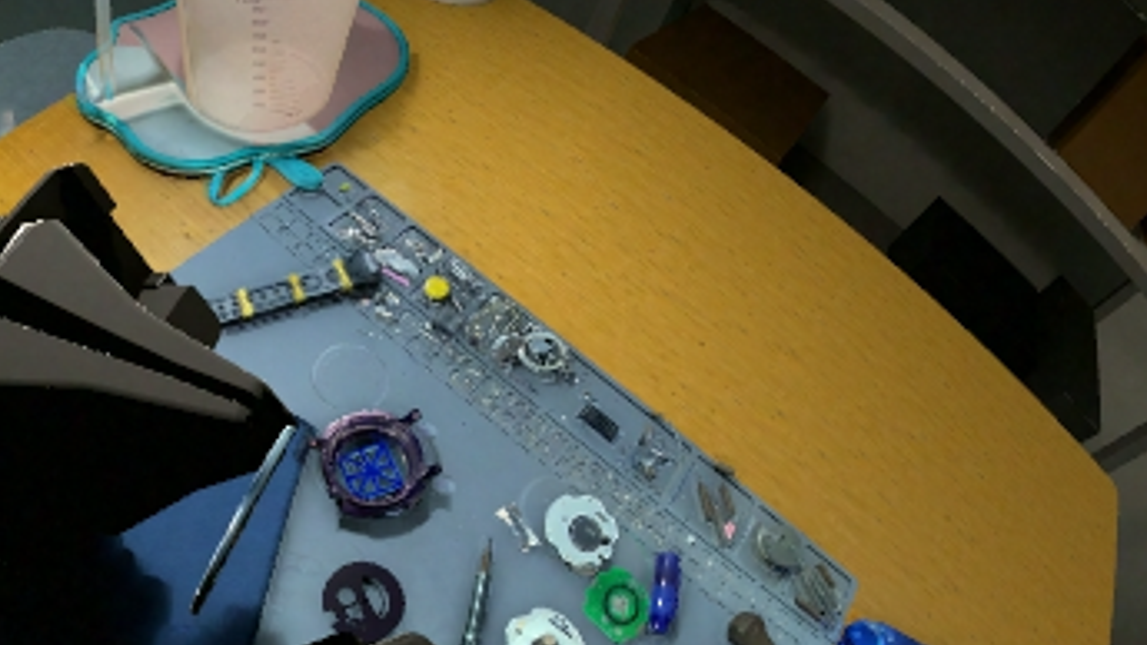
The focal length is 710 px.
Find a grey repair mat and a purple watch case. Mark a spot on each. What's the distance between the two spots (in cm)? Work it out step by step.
Grey repair mat: pixel (327, 377), depth: about 35.7 cm
Purple watch case: pixel (374, 460), depth: about 33.7 cm
Offset across the image: about 4.9 cm
Depth offset = 35.7 - 33.7 = 2.0 cm
Distance = sqrt(offset across the image^2 + depth offset^2) = sqrt(4.9^2 + 2.0^2) = 5.3 cm
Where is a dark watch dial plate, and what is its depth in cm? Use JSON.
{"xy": [390, 626], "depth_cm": 30.0}
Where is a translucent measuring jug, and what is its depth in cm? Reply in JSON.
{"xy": [234, 41], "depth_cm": 34.3}
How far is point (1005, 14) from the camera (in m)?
0.624
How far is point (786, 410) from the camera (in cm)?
44.0
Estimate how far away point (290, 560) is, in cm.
30.4
